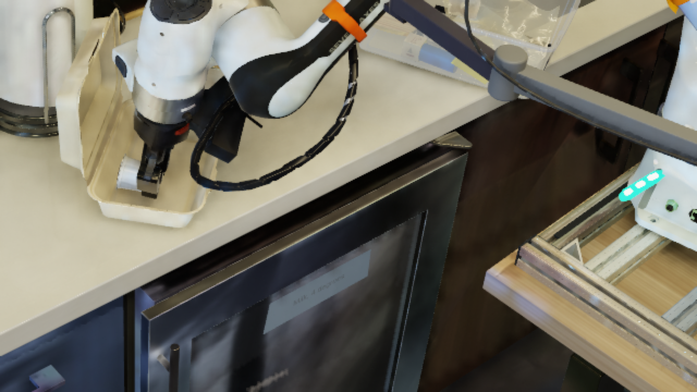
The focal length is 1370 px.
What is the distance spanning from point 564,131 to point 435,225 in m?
0.39

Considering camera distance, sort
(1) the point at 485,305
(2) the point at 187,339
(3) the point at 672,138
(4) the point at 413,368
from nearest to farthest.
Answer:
(3) the point at 672,138, (2) the point at 187,339, (4) the point at 413,368, (1) the point at 485,305

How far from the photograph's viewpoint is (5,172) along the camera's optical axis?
6.118 feet

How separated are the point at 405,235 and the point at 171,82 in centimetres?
62.1

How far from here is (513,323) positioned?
2721mm

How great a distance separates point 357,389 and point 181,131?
763 millimetres

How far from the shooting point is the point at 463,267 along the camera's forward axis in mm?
2433

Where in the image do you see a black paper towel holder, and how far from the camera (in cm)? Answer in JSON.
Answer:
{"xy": [16, 111], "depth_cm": 192.5}

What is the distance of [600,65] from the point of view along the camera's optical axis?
2.36m

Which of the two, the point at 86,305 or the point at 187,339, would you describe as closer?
the point at 86,305

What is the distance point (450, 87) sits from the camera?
2119 millimetres

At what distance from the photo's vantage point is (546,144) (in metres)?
2.39

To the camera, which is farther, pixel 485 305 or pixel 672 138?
pixel 485 305

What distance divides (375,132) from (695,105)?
1.535ft

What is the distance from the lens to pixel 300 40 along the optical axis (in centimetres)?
158.3

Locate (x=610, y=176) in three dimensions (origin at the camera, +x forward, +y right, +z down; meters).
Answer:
(2.647, 0.507, -0.037)

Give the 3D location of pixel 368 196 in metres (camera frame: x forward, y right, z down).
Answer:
(1.988, 0.029, 0.001)

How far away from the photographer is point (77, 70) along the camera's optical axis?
5.720 feet
